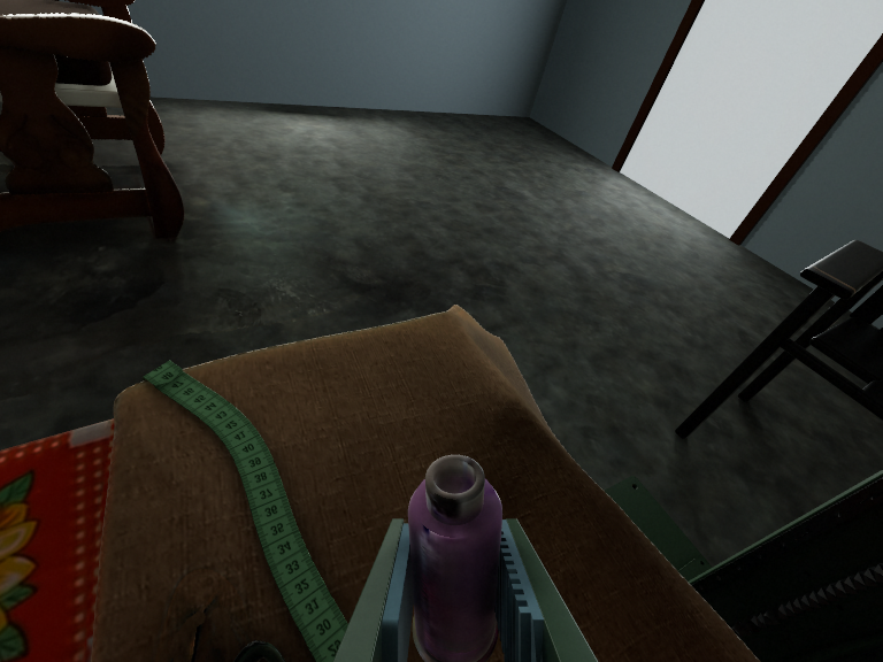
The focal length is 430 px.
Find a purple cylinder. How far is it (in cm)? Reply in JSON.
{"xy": [452, 520], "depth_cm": 9.9}
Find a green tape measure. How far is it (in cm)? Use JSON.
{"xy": [296, 570], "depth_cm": 20.4}
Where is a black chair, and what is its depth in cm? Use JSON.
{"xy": [842, 268], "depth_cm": 101.5}
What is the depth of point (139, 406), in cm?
25.2
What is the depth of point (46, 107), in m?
1.17
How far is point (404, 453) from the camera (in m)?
0.27
